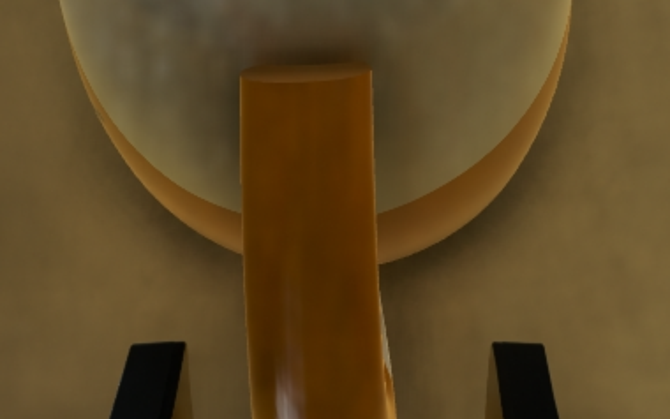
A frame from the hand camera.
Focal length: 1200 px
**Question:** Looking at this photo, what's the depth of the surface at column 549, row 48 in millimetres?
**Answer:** 178

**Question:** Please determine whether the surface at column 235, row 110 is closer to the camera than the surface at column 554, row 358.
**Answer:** yes

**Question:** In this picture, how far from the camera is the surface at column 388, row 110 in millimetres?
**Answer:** 157

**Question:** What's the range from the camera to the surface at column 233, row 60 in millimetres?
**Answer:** 147

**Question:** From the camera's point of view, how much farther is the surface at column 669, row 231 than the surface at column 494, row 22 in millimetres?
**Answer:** 70

